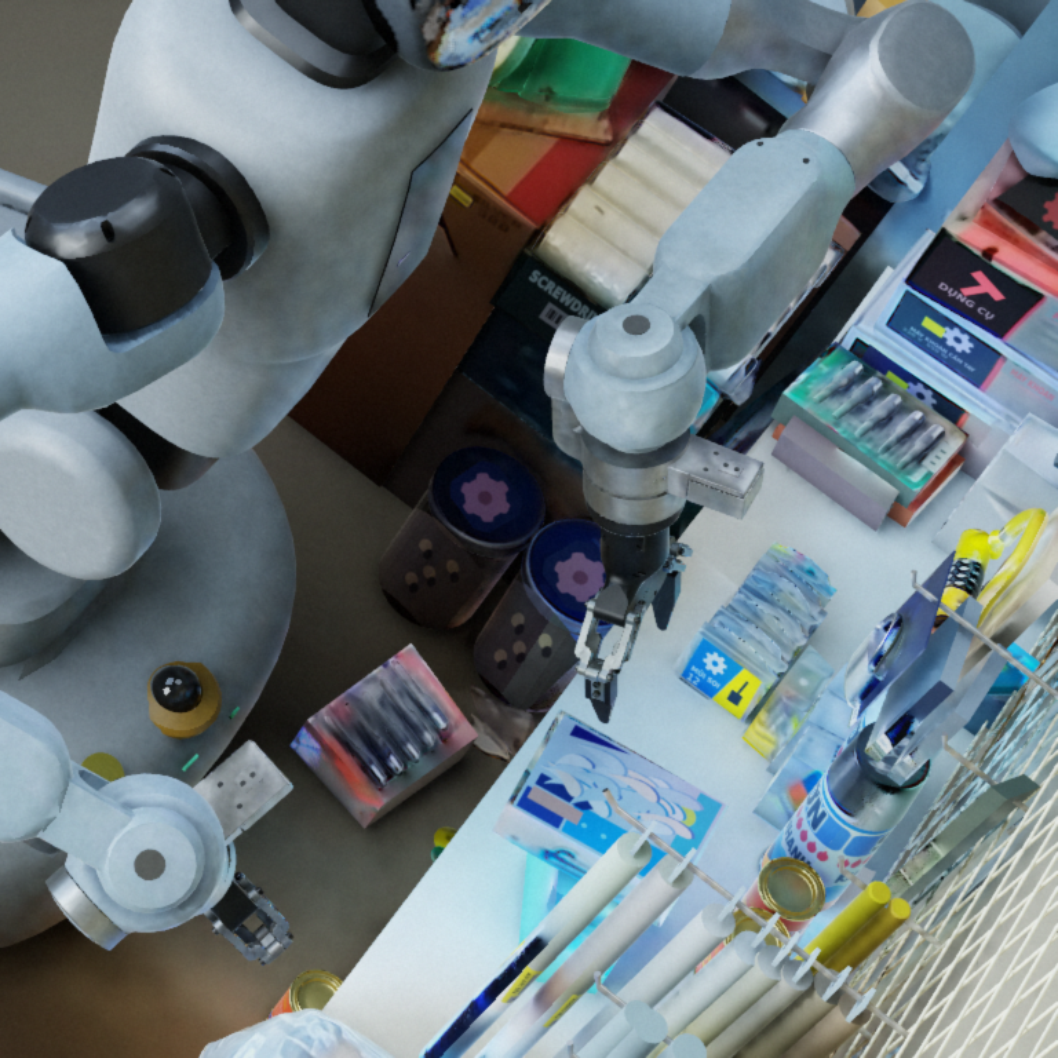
The hanging blue-grey package located at 945,649 is how far from the padlock located at 889,644? Reply in plain English.
Answer:
Roughly 0.04 m.
Set the gripper width for the red box located at 357,740: how wide is it? Reply in plain English.
Answer:
That'd be about 0.14 m.
Of the green blister card located at 835,396 and the padlock located at 889,644, which lies nearer to the camera? Reply in plain English.
Answer:
The padlock is closest.
Which one is more distant from the lens: the red box located at 357,740 or the long dark strip located at 931,860? Reply in plain English.
Answer:
I'd go with the red box.
